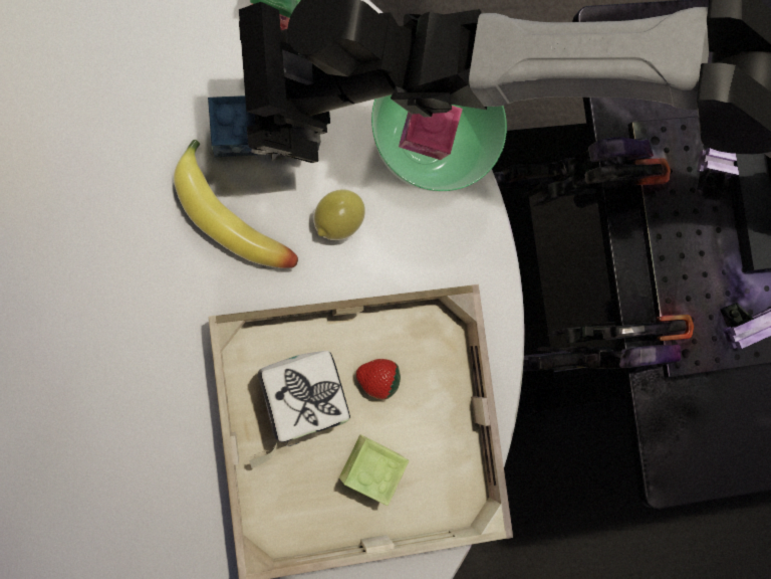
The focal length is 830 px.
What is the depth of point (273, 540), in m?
0.921
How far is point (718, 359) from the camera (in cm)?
97.7
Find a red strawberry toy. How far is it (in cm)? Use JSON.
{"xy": [386, 380], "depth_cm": 91.6}
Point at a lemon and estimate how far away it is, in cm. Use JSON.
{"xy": [336, 218], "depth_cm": 91.5}
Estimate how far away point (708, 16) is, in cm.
61.5
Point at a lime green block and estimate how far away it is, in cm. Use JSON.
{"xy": [378, 479], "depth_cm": 89.5}
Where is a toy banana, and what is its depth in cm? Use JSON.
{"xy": [207, 214], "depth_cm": 90.7}
